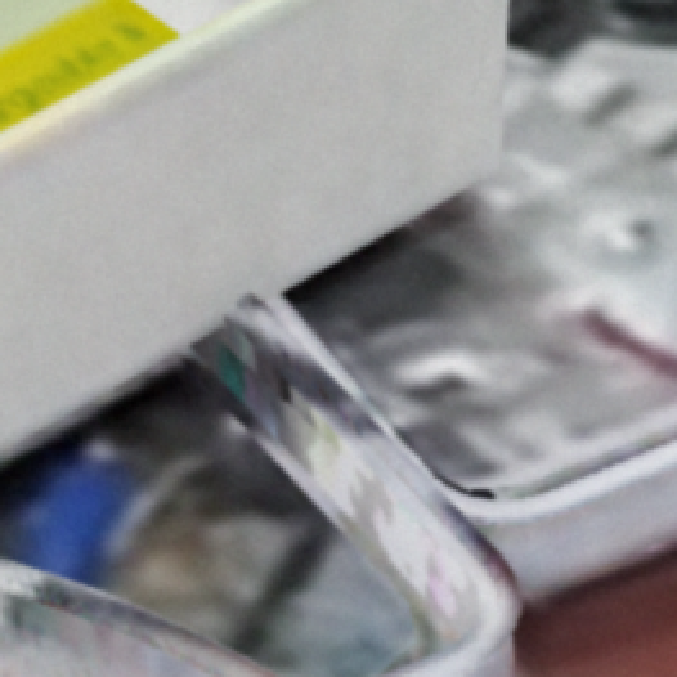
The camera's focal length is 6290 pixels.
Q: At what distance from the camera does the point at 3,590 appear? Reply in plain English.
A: About 53.4 cm from the camera.
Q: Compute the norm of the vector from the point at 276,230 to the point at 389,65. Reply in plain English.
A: Roughly 2.2 cm in a straight line.
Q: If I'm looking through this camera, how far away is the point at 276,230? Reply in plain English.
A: Estimated at 67.9 cm.
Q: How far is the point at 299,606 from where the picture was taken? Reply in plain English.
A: About 65.8 cm.
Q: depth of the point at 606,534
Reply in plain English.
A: The depth is 65.9 cm.
